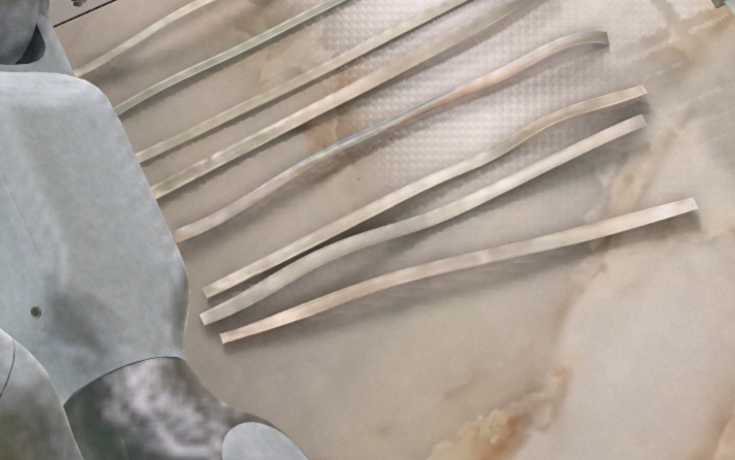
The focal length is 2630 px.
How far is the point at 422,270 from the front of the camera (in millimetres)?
1714

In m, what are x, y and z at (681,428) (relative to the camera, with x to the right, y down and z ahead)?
(0.201, 0.127, 1.683)

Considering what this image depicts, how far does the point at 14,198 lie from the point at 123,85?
0.473 metres

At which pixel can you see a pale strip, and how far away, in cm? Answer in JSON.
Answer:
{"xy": [570, 39], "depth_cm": 178.0}

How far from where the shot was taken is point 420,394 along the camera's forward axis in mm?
1690

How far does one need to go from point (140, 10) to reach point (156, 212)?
0.461 m

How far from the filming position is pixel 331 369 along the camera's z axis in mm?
1696

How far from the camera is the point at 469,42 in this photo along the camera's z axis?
5.872ft

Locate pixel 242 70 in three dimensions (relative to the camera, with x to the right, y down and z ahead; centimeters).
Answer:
(-8.4, -10.8, 177.9)

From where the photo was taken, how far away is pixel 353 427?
1681mm

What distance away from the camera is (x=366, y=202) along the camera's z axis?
1.742 meters

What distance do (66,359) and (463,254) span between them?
48.4cm

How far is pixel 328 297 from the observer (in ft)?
5.600

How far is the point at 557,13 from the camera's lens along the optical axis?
179.9cm

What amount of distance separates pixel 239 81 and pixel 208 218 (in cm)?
10.4
